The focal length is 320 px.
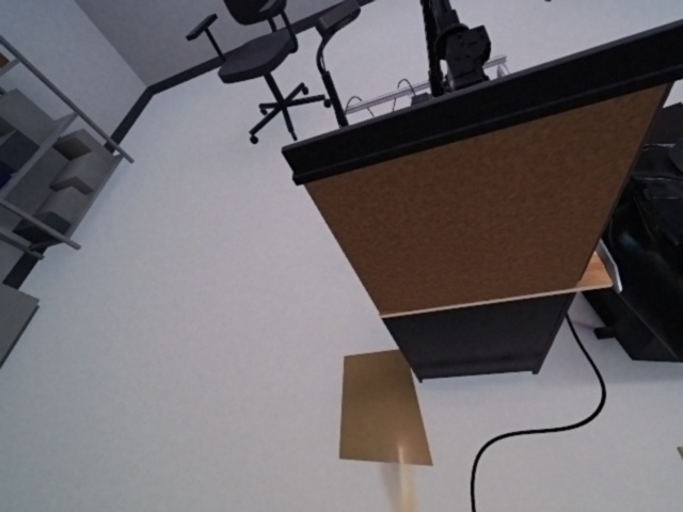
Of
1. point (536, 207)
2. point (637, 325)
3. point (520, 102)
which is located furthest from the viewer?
point (637, 325)

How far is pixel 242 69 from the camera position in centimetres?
188.2

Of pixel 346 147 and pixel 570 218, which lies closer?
pixel 346 147

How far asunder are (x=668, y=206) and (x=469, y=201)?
43.5 centimetres

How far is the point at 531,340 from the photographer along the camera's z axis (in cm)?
72.5

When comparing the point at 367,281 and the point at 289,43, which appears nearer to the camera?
the point at 367,281

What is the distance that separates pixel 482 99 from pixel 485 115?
16 mm

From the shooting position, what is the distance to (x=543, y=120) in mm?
290

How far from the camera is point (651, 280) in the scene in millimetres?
665

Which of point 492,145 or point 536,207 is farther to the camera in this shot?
point 536,207

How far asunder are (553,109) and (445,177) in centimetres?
10.8

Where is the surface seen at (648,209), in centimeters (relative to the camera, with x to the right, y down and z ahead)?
(54.0, -8.2, 55.9)

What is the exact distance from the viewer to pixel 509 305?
1.924ft

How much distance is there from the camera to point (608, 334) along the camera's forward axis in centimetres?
90.7

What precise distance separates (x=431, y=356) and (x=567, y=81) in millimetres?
694

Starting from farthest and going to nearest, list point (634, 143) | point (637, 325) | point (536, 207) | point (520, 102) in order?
point (637, 325) → point (536, 207) → point (634, 143) → point (520, 102)

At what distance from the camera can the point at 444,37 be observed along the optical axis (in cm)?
40.6

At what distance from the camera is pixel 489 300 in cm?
56.6

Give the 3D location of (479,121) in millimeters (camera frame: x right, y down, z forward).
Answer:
(127, -124, 292)

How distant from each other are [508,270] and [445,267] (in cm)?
9.9

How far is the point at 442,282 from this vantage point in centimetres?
52.1

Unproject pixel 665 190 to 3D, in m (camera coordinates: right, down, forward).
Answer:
(0.581, -0.118, 0.570)

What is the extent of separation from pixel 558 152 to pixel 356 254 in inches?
10.50
